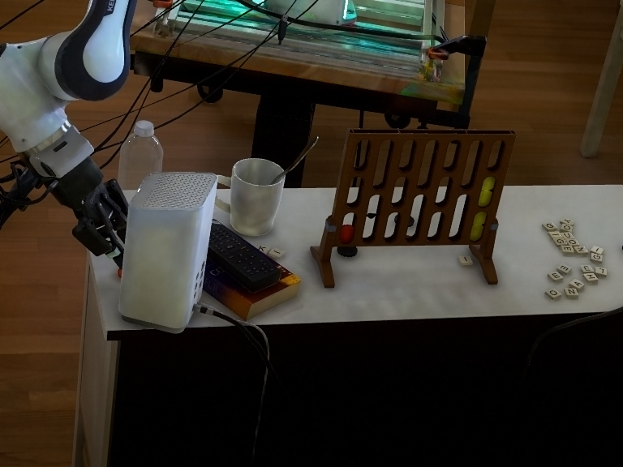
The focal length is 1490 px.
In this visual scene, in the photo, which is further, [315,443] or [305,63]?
[305,63]

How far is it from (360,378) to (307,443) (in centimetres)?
14.5

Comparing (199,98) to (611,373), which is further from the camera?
(199,98)

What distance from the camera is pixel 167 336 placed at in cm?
210.7

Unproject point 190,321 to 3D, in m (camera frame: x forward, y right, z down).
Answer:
(2.118, -0.173, 0.125)

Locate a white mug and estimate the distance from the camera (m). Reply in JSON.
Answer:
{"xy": [250, 215], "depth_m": 2.287}

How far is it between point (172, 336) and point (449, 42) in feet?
2.631

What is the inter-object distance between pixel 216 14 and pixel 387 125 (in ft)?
4.415

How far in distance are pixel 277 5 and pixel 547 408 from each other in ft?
2.725

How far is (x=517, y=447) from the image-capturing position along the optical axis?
95.59 inches

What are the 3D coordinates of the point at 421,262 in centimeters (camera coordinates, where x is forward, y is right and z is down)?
(232.5, 17.2, 4.5)

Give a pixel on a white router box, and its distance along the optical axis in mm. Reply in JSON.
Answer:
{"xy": [157, 223], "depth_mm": 1990}

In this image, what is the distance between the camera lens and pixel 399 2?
2758 millimetres

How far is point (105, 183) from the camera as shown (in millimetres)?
2173

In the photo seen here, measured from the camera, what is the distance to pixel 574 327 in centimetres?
230.0

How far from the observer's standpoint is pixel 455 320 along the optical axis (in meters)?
2.222

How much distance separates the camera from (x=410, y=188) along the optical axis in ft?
7.250

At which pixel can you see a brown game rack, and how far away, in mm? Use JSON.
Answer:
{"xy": [404, 209], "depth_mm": 2230}

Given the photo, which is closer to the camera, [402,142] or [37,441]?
[402,142]

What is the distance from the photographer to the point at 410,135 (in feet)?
7.068
